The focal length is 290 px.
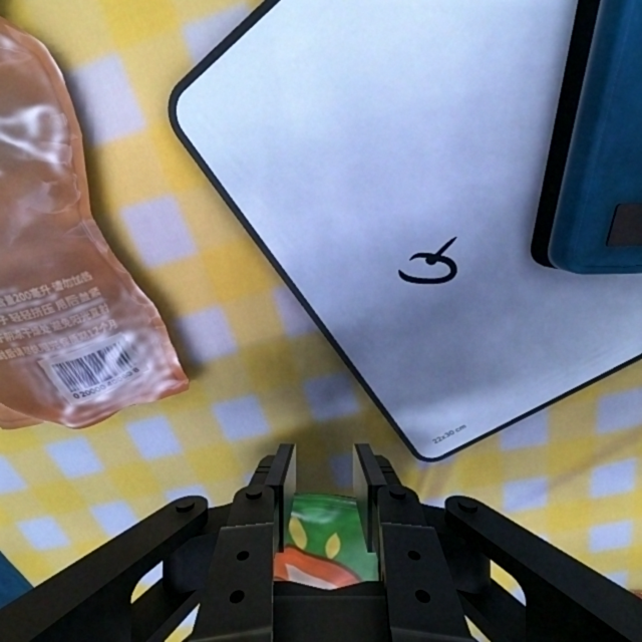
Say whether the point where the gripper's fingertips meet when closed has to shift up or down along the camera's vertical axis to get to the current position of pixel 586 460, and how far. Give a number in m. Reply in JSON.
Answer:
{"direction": "down", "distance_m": 0.022}

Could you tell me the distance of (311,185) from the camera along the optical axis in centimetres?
12.8

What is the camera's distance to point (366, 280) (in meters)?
0.141

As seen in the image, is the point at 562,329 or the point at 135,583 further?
the point at 562,329

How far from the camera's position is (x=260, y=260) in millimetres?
143

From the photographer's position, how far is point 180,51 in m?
0.117

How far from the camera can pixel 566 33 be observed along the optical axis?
0.364ft

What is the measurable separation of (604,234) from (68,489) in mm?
318

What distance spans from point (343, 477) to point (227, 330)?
0.119 meters

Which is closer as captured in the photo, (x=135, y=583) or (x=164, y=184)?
(x=135, y=583)

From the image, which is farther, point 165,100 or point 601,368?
point 601,368

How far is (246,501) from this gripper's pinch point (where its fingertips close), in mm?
48

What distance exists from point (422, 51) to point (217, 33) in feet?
0.264

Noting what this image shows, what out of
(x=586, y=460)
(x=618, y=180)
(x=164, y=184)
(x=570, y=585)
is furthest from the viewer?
(x=586, y=460)

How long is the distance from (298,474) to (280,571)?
5.5cm

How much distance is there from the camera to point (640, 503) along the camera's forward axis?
0.195m

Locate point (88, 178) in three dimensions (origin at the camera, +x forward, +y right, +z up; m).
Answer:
(0.132, -0.104, 0.064)

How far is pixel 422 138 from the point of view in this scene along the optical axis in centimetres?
12.2

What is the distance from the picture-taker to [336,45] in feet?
0.368

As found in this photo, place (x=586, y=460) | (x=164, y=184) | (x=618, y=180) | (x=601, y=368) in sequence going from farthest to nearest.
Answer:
(x=586, y=460) → (x=601, y=368) → (x=164, y=184) → (x=618, y=180)

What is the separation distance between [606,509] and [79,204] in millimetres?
351

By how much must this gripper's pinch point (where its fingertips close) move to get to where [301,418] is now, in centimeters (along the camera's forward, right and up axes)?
(4.7, -1.3, 0.7)

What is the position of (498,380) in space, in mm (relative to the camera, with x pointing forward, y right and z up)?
(159, 96, -32)

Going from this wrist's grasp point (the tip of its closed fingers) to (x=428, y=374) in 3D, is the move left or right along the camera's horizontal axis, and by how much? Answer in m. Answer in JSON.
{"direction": "right", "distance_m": 0.057}

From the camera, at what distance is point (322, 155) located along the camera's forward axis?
124mm

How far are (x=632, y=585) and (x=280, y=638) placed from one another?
0.332 m

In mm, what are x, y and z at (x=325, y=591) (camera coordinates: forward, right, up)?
(59, 1, -54)
